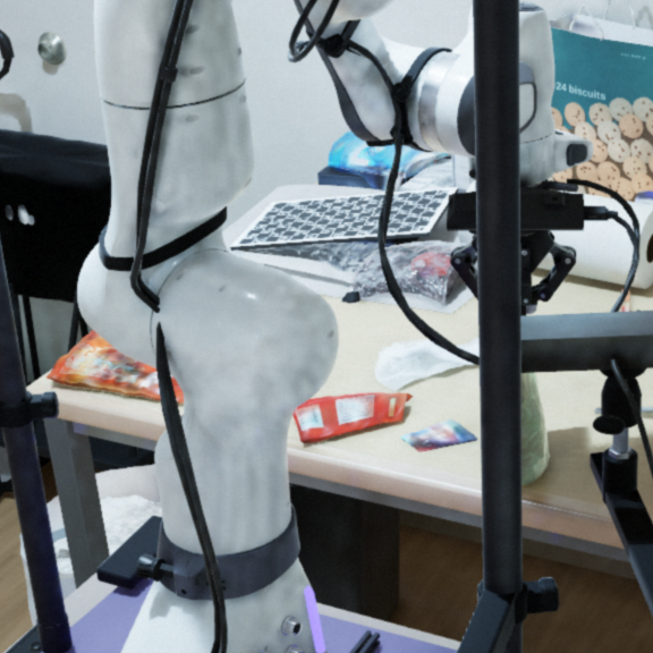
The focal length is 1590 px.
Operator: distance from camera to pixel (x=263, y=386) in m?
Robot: 1.19
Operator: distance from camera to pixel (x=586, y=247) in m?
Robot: 2.12
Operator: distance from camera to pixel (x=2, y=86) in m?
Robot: 3.04
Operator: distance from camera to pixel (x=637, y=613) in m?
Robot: 2.71
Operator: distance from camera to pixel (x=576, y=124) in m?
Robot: 2.35
